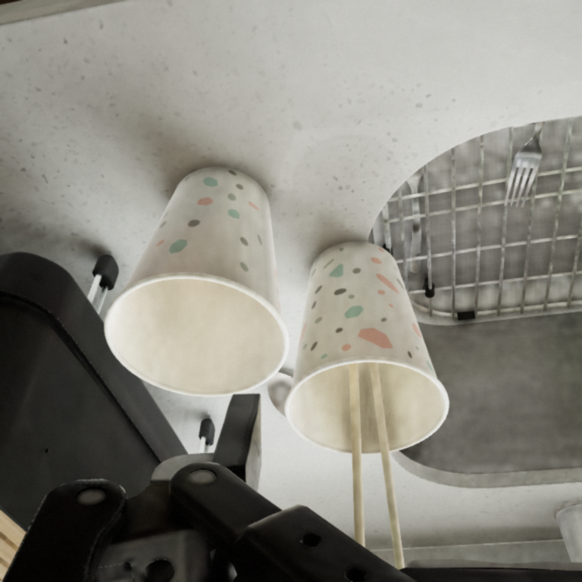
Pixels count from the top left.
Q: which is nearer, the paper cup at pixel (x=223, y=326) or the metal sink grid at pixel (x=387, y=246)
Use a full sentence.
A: Between the paper cup at pixel (x=223, y=326) and the metal sink grid at pixel (x=387, y=246), the one that comes first in depth is the paper cup.
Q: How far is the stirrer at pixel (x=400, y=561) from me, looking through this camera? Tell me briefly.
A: The stirrer at pixel (x=400, y=561) sits 33.5 centimetres from the camera.
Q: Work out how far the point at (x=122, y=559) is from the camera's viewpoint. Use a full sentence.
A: Seen from the camera, the point at (x=122, y=559) lies at a depth of 10.2 centimetres.
